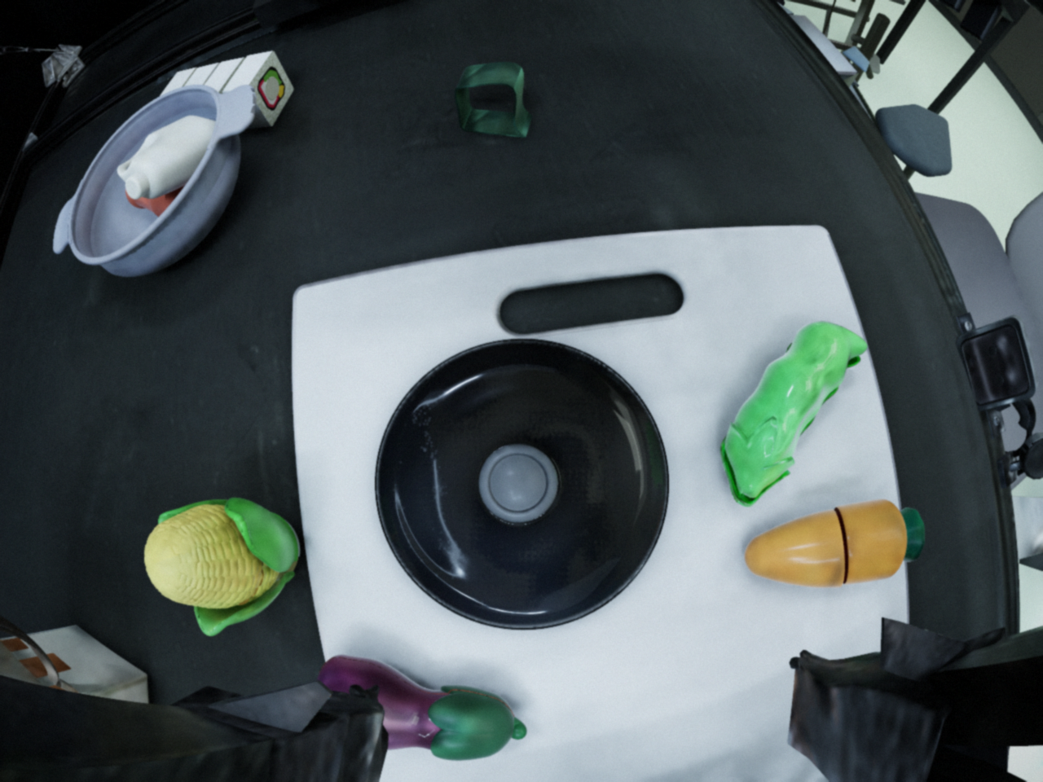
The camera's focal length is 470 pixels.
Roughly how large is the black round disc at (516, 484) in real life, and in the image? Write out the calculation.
Real span ~ 11.4 cm
Endpoints: (374, 484), (668, 484)
Span in the image = 668 - 374 = 294 px
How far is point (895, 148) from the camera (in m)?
0.444
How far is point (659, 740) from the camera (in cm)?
15.6
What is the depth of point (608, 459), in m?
0.172
